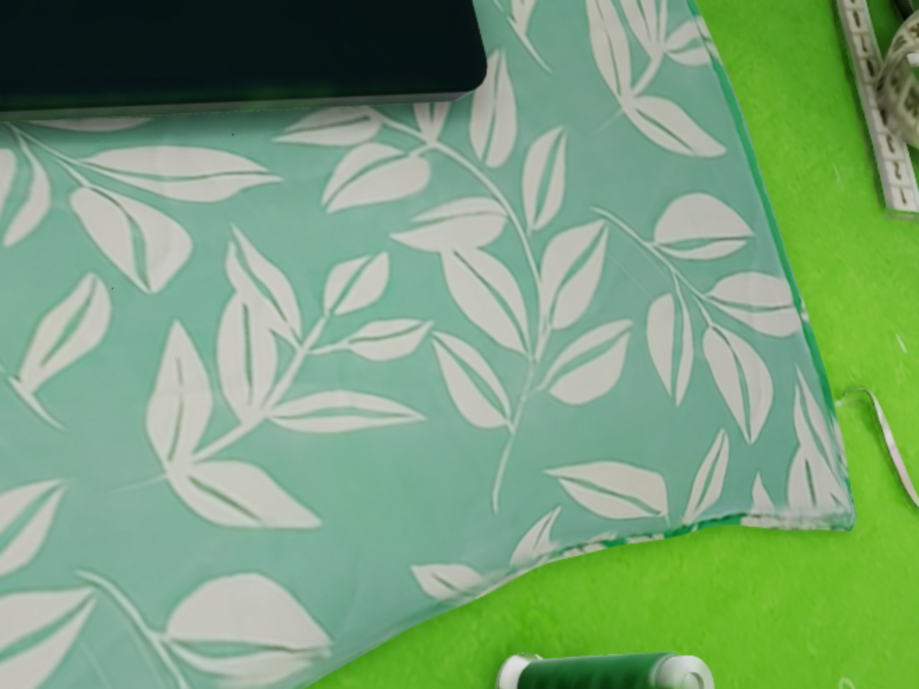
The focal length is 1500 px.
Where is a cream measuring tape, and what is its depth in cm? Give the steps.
Position in the image: (907, 122)
Endpoints: (911, 15), (911, 211)
Size in the image = 211 − 15 = 196 px
Actual size ≈ 7.3 cm
Depth = focal length × actual size / size in the image = 1500 × 7.3 / 196 = 55.9 cm
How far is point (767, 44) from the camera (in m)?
0.54
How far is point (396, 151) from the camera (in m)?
0.44
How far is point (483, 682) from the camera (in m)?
0.42
